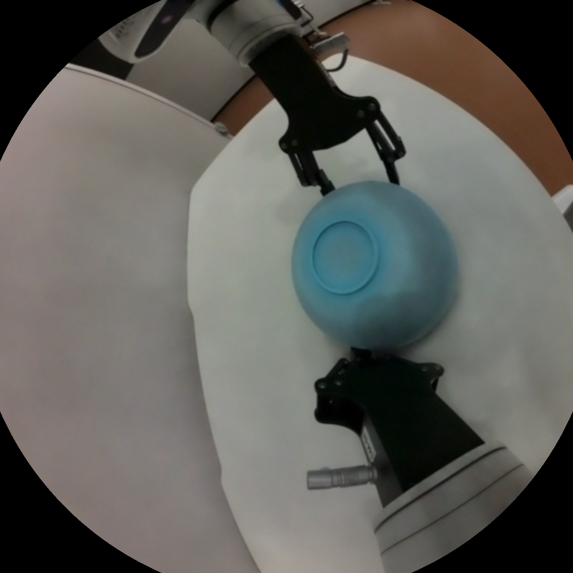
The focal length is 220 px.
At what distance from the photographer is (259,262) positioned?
31.0 cm

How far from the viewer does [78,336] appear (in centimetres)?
24.0

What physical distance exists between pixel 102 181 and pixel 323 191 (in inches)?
22.45

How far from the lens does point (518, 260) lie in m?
0.10

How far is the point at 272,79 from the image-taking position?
10.7 centimetres

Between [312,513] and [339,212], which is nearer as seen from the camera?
[339,212]

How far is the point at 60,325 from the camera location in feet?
0.72

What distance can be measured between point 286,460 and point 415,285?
0.27 meters

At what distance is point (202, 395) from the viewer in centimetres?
38.1

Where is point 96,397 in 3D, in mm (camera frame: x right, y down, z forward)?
(-316, 184, 223)

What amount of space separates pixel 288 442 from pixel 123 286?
1.328 feet

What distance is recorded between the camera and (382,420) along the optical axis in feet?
0.26

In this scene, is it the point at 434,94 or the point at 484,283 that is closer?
the point at 484,283

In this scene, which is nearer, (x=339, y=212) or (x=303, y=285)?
(x=339, y=212)

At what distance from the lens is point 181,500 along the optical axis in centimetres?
22.0

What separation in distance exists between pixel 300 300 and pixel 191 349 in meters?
0.35

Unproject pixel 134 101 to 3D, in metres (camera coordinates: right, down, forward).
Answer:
(-0.670, -0.817, 0.526)
